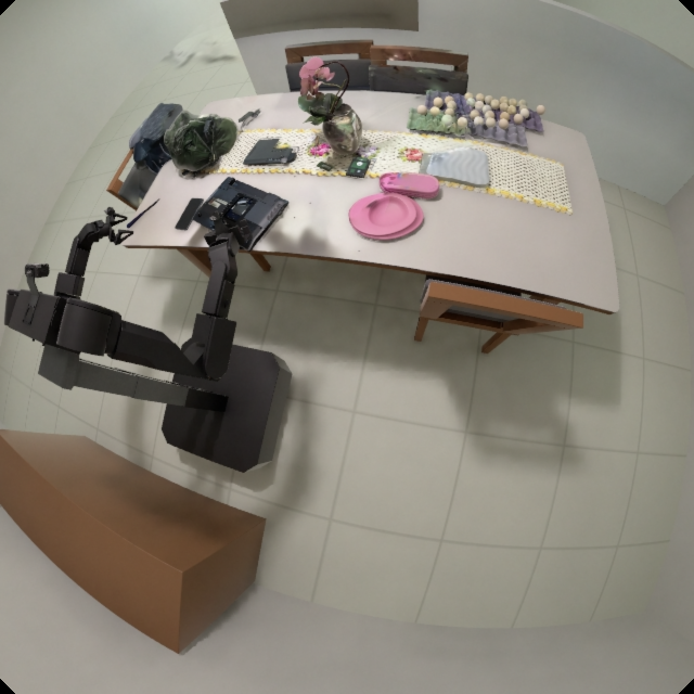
Could you estimate how far the cream crocheted table runner at pixel (395,150) is from the camera (centimetres)?
=> 116.1 cm.
Could you estimate how far the spot at (36,468) is from the camera (centimetres)?
=> 101.9 cm.
Could you estimate how far the chair at pixel (484,307) is from the camera (centimetres)?
=> 76.4 cm.
Could you estimate how far the spot at (187,460) is from the camera (centimetres)?
=> 176.0 cm.
Could you estimate how far the spot at (55,515) is from the camera (centimetres)?
=> 93.7 cm.
Could you estimate how far the spot at (100,259) is from the camera (centimetres)?
=> 227.4 cm.
